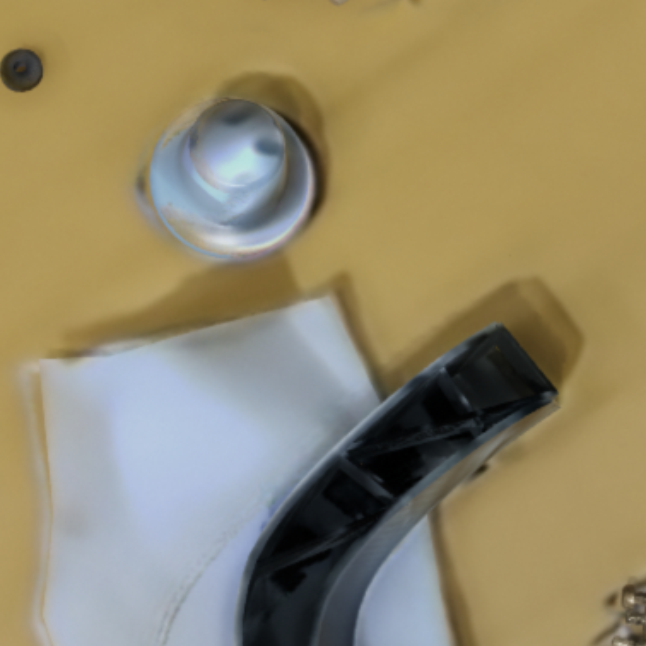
The camera sees the black carry handle at pixel column 351, row 527 at a depth of 43.6 centimetres.
In the real scene, the black carry handle at pixel column 351, row 527 and the silver knob at pixel column 252, row 202 are separated by 7.3 centimetres, point to point.
The camera sees the silver knob at pixel column 252, row 202 at a depth of 46.8 centimetres.
Straight-line distance, the spot at pixel column 132, row 14 to the spot at pixel column 132, row 549: 11.6 centimetres.
A straight line from the spot at pixel column 580, row 328 to the spot at pixel column 340, row 248 would be 5.1 centimetres long.
